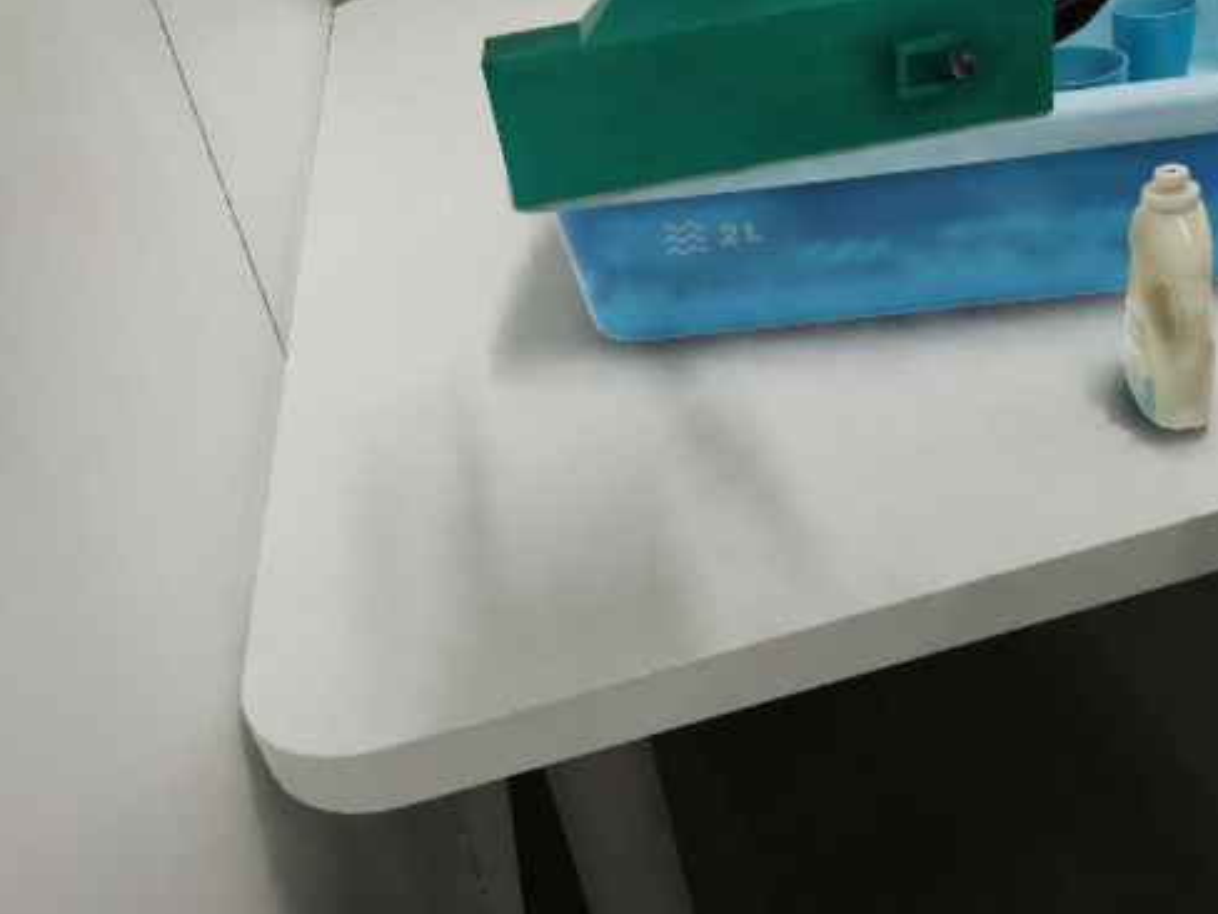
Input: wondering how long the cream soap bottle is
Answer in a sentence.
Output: Lengthwise, the cream soap bottle comes in at around 9.6 cm.
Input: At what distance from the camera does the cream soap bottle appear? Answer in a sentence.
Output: Along the camera's viewing axis, the cream soap bottle is 44.5 cm out.
